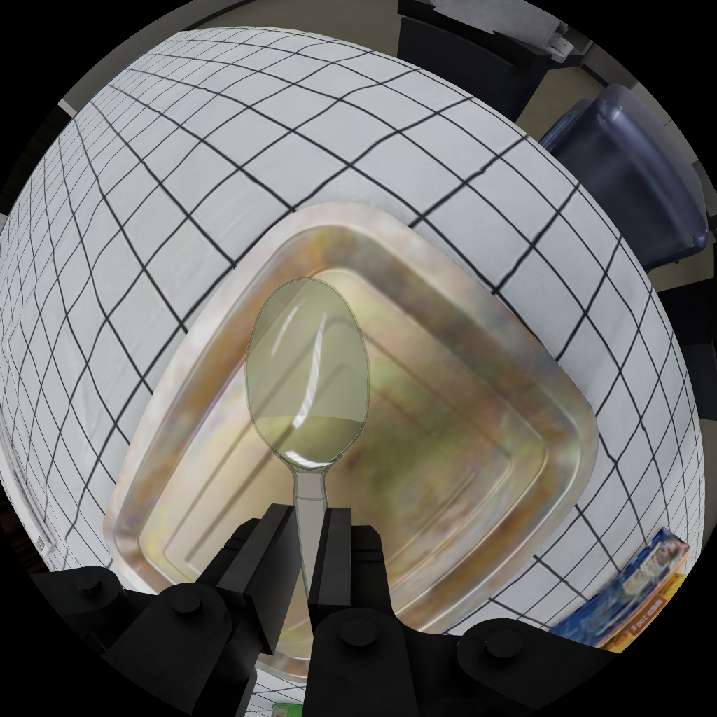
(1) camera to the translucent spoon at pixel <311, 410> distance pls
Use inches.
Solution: about 2.7in
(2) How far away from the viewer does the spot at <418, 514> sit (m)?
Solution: about 0.104m
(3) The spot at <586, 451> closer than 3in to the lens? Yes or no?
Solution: no
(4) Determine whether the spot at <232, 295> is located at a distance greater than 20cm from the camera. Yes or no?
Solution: no
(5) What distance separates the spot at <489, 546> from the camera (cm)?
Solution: about 9.9cm
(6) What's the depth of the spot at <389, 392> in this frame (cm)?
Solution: about 10.5cm
